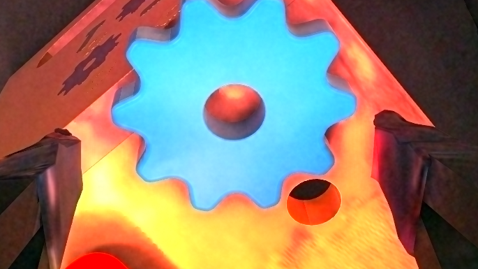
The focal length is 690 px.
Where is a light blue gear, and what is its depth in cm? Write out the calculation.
Pixel: (187, 154)
Endpoints: (112, 101), (353, 92)
Size in the image = sqrt((353 - 112)^2 + (101 - 92)^2) = 241 px
Actual size: about 5.3 cm
Depth = focal length * actual size / size in the image = 690 * 5.3 / 241 = 15.2 cm
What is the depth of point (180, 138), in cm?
15.3
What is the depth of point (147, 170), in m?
0.156
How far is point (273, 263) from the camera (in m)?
0.180
